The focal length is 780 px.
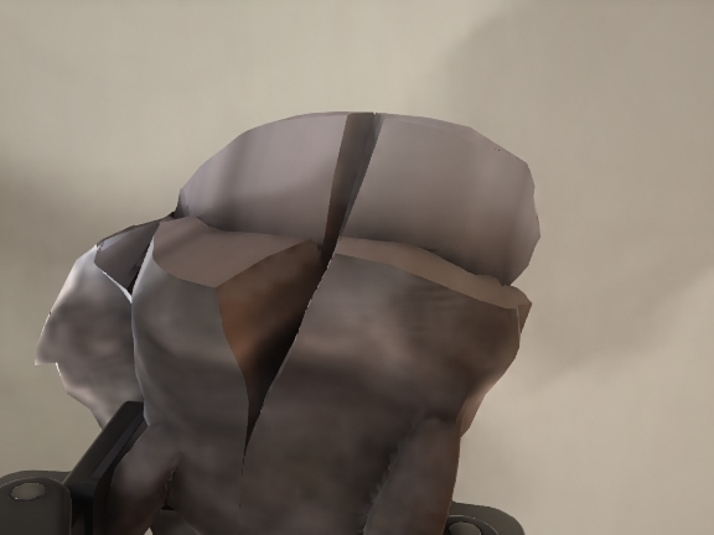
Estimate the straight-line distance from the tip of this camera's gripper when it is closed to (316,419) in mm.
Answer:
51

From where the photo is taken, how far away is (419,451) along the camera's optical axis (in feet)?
0.37

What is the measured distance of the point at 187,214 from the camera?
0.468 feet

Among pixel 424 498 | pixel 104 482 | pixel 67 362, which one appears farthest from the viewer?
pixel 67 362

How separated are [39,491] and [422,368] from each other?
61mm

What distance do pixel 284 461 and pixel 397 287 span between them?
0.112 feet

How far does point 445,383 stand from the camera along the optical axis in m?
0.11

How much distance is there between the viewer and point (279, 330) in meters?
0.13

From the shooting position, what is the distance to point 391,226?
132 millimetres

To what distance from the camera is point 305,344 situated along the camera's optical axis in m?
0.12

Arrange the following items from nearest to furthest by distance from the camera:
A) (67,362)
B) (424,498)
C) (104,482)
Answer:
(424,498) < (104,482) < (67,362)

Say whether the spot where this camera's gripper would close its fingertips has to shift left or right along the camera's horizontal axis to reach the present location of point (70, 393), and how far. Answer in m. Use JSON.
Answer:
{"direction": "left", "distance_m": 0.044}

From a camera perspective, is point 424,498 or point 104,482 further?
point 104,482

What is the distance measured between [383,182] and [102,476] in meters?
0.07

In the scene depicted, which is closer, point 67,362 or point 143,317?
point 143,317

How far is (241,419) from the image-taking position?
124 millimetres

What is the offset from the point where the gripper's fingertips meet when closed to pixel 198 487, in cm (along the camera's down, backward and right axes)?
(-0.1, 3.4, -1.1)

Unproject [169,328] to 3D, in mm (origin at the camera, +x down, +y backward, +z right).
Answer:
(9, -117, -28)

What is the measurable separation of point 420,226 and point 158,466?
0.06 m

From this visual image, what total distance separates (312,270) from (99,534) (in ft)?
0.19

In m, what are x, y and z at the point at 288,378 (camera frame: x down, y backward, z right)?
(0.017, -0.118, -0.010)

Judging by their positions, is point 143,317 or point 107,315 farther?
point 107,315

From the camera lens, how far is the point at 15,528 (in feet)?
0.36

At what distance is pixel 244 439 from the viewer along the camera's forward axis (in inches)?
4.89

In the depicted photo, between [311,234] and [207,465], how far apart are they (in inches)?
1.67

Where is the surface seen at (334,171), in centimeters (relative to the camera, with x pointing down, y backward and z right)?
(-1.6, -13.2, -0.4)
